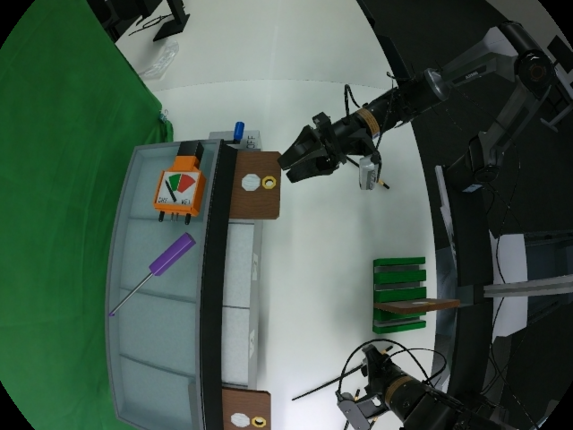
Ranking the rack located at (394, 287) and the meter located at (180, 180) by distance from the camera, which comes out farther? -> the rack
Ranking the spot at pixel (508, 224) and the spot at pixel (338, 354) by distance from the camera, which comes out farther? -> the spot at pixel (508, 224)
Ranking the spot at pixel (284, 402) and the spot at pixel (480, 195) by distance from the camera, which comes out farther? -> the spot at pixel (480, 195)
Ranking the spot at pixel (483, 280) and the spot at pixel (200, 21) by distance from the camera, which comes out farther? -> the spot at pixel (200, 21)
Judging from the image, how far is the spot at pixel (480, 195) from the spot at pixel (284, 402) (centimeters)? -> 70.5 cm
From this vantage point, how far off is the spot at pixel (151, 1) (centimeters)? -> 49.9 cm
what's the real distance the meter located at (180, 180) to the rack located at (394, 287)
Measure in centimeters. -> 44.6 cm
